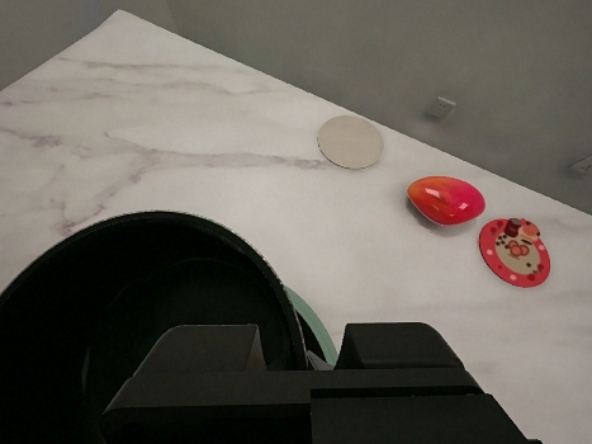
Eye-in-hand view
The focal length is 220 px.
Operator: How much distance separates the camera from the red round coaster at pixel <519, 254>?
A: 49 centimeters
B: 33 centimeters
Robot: B
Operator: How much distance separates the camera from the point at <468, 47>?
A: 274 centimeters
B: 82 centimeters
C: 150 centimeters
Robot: B
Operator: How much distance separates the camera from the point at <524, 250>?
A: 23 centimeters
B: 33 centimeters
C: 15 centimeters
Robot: B
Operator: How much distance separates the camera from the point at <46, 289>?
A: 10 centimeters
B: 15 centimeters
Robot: B
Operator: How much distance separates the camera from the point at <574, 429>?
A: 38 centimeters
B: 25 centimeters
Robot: B
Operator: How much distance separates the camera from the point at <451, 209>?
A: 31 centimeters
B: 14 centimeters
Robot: A
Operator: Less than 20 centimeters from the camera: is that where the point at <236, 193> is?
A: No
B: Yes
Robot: A
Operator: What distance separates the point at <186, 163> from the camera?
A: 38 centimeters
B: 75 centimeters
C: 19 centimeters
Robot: A
